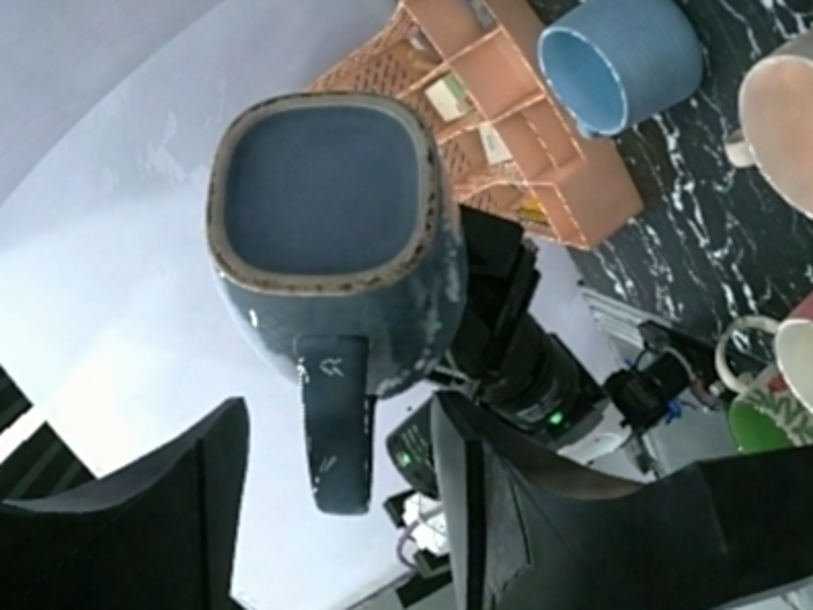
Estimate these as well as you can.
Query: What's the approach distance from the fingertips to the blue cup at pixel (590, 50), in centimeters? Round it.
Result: 32
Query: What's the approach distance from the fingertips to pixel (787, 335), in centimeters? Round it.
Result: 8
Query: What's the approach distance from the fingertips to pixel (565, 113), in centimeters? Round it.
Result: 38
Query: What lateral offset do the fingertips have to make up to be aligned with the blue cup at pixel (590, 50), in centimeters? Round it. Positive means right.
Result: 20
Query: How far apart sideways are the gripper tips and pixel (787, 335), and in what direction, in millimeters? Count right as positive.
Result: 280
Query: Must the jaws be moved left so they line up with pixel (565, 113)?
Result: No.
